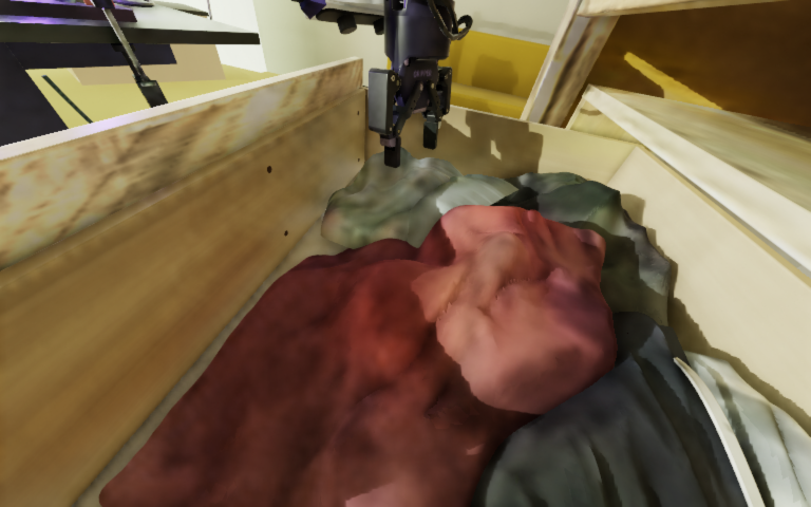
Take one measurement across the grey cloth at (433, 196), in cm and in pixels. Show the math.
Actual span ≈ 28.3 cm
Endpoints: (329, 198), (514, 195)
Span in the image = sqrt((514 - 329)^2 + (198 - 195)^2) = 185 px
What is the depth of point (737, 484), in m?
0.14
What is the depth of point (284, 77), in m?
0.26
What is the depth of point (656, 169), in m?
0.35
